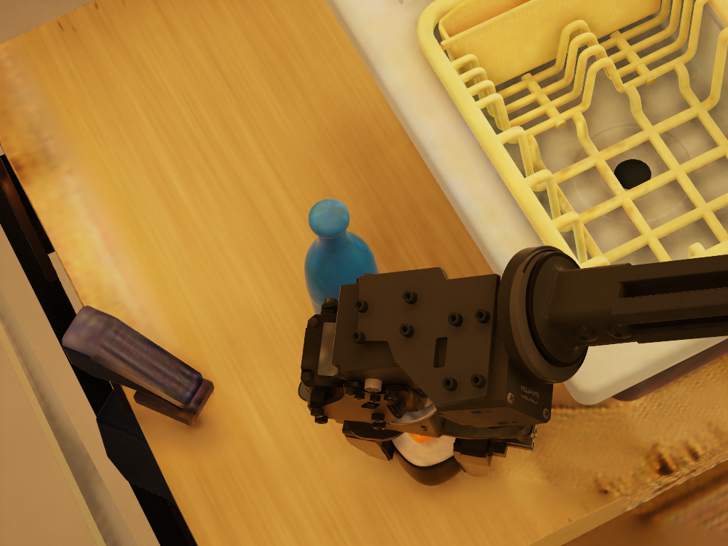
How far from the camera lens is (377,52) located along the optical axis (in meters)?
0.977

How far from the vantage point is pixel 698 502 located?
37.52 inches

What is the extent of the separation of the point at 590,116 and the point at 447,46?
8.5cm

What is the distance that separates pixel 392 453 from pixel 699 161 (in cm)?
19.7

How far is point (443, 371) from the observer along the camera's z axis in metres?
0.747

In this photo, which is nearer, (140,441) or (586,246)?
(586,246)

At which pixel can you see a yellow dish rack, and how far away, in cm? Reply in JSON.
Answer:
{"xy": [507, 35], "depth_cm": 98.2}

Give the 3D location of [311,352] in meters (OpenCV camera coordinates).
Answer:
(-0.021, 0.031, 0.826)

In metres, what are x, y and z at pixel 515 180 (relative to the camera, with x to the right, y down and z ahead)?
(0.066, -0.040, 0.927)

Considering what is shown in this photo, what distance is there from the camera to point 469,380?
73.9 centimetres

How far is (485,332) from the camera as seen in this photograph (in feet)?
2.431

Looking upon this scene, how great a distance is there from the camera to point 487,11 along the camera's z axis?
0.986 meters

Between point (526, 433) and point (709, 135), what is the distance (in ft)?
0.648

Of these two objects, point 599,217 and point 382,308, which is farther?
point 599,217

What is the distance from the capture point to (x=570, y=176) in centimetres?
98.7

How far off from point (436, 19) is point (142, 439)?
0.252 m

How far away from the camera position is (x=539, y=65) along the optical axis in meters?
1.003
